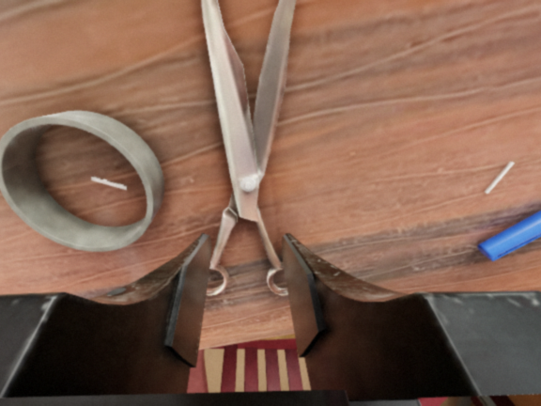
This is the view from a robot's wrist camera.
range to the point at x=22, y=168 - 0.10 m
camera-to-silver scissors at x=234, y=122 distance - 0.11 m
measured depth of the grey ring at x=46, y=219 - 0.11 m
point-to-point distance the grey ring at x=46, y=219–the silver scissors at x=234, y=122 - 0.11 m
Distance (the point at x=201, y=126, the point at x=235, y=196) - 0.04 m
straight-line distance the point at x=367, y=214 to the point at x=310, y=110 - 0.07 m
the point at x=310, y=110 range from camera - 0.12 m
